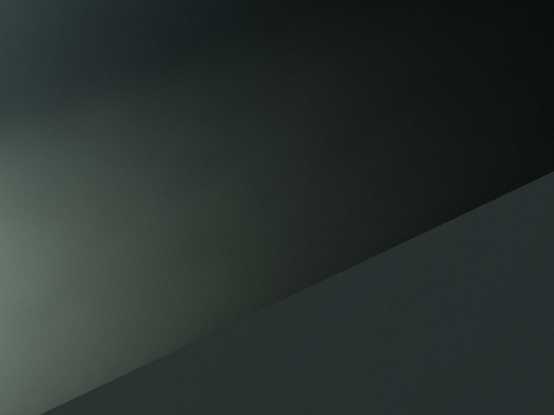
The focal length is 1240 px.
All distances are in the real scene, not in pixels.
- the spot at (330, 229) to the spot at (142, 115) straight line: 0.75 m
- more distant of the spot at (40, 82) / the spot at (285, 186): the spot at (285, 186)
- camera range to the spot at (83, 203): 2.39 m
